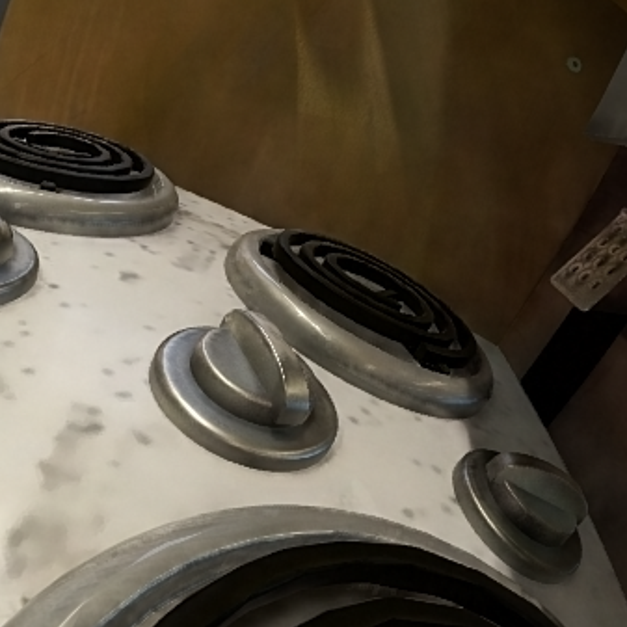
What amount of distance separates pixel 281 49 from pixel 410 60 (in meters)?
0.071

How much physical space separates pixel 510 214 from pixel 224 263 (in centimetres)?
17.7

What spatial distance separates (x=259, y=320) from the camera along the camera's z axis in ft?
0.413

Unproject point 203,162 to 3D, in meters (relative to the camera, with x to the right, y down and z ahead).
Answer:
(-0.063, -0.090, 0.280)

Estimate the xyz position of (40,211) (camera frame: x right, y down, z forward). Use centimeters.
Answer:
(-9.5, -3.9, 15.6)

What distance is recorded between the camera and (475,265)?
0.965ft

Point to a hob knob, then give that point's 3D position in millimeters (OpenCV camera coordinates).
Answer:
(557, 508), at (77, 57, 133)

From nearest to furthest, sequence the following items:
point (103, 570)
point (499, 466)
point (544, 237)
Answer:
1. point (103, 570)
2. point (499, 466)
3. point (544, 237)

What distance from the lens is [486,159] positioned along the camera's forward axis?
27.0 centimetres

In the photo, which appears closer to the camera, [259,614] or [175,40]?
[259,614]

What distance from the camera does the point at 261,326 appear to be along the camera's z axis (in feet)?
0.403

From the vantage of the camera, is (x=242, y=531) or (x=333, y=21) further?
(x=333, y=21)

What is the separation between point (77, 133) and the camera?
0.233 m

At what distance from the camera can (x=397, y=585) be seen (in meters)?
0.078

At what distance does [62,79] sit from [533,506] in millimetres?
326

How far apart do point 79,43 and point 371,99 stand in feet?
0.584

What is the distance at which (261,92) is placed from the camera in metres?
0.263

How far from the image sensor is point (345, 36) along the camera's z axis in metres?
0.249
